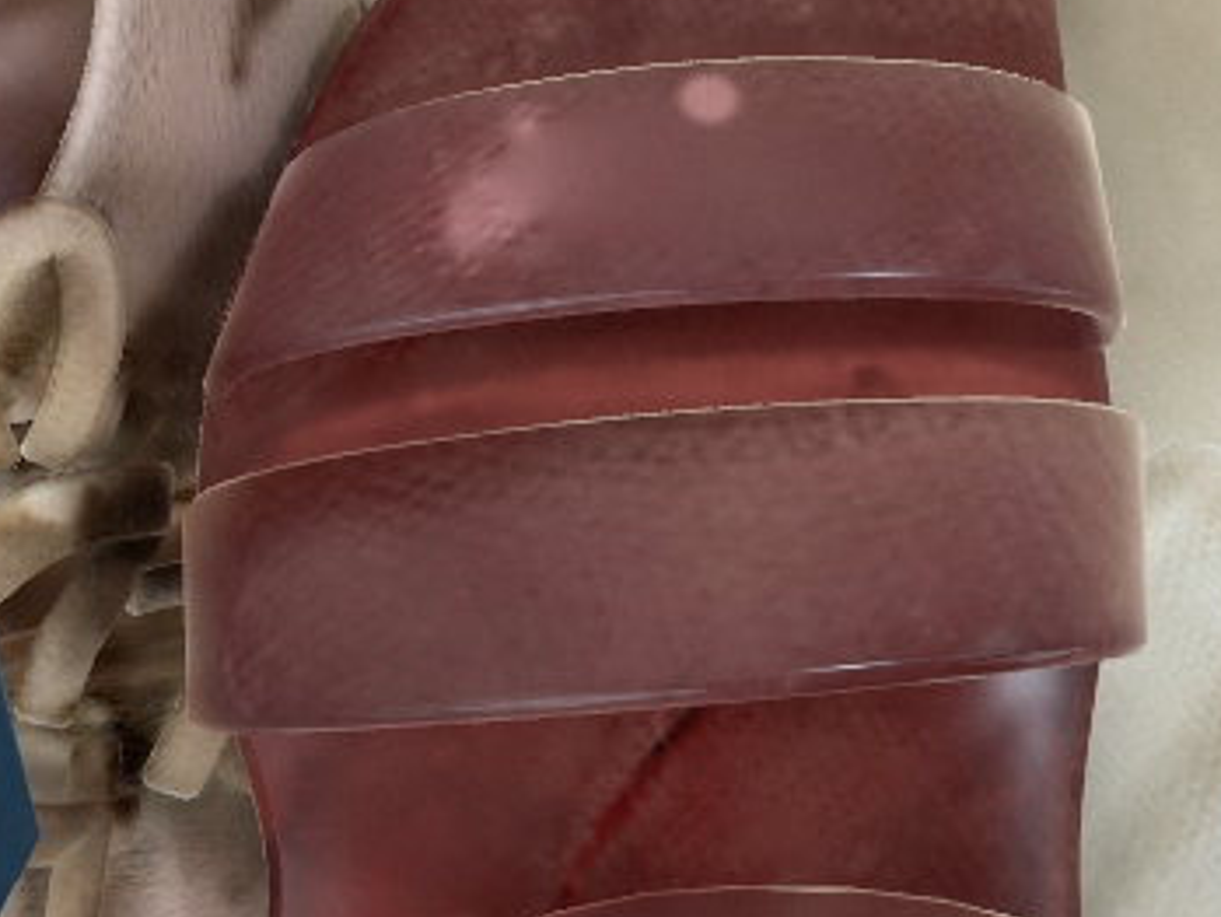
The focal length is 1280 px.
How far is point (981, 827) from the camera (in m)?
0.104
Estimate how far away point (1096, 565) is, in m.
0.082
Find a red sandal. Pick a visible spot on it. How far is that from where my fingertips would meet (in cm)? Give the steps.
Where the fingertips would meet: at (642, 735), depth ≈ 9.7 cm
Red sandal: at (746, 190), depth ≈ 9.0 cm
Forward = object depth - fingertip depth = 9.0 - 9.7 = -0.7 cm
Right of the fingertips ≈ 0.7 cm
Down from the fingertips ≈ -4.0 cm
Straight-line distance = √(forward² + right² + down²) = √((-0.7)² + 0.7² + (-4.0)²) = 4.1 cm
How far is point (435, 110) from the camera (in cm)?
9.7
